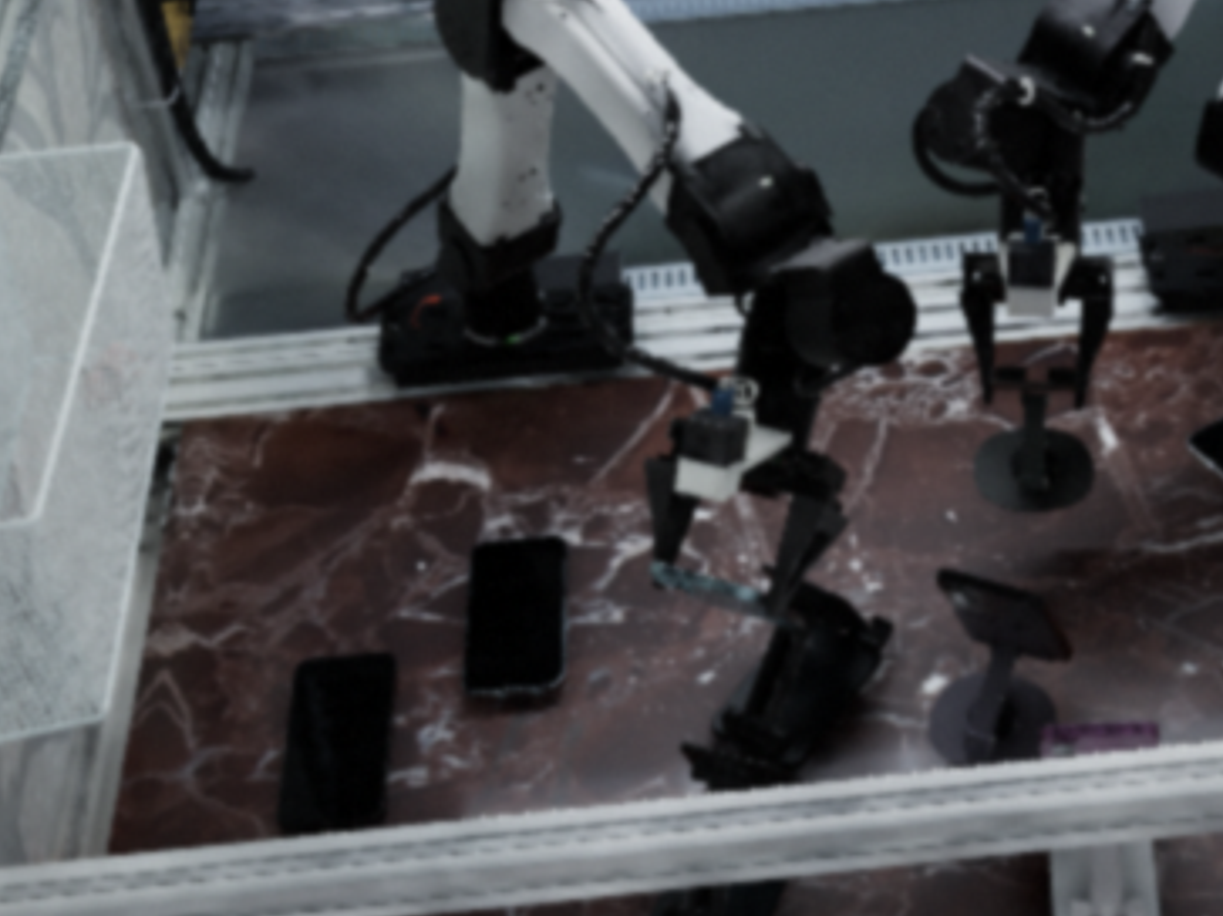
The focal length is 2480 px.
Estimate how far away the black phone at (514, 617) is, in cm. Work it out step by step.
Real size ≈ 7.2 cm
Opposite edges: (465, 616), (565, 619)
Size in the image = √((565 - 465)² + (619 - 616)²) = 100 px
Depth = focal length × real size / size in the image = 2480 × 7.2 / 100 = 178.6 cm
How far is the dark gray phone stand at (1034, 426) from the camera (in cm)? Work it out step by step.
Real size ≈ 9.1 cm
Opposite edges: (1034, 380), (1034, 511)
Size in the image = 511 - 380 = 131 px
Depth = focal length × real size / size in the image = 2480 × 9.1 / 131 = 172.3 cm
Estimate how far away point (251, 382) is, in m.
1.972
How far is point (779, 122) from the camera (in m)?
2.194
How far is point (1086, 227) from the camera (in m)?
2.044
